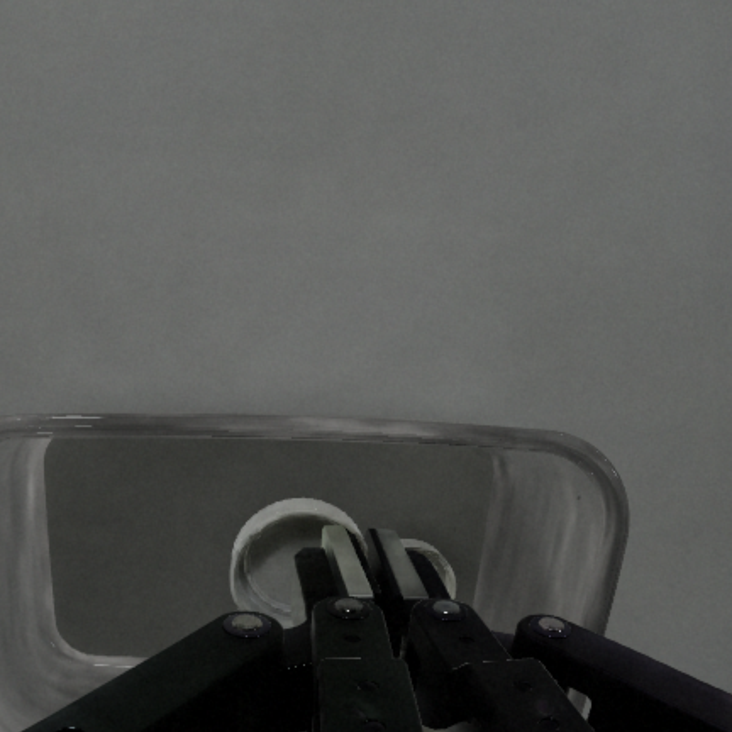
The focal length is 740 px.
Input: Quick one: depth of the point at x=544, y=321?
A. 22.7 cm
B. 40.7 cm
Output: A. 22.7 cm
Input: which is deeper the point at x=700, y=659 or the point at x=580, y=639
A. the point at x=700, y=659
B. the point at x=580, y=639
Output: A. the point at x=700, y=659
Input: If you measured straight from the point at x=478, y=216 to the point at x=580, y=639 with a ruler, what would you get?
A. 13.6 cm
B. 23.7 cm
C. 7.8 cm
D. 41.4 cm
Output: A. 13.6 cm
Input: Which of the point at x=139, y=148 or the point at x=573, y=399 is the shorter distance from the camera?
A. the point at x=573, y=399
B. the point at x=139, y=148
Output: B. the point at x=139, y=148
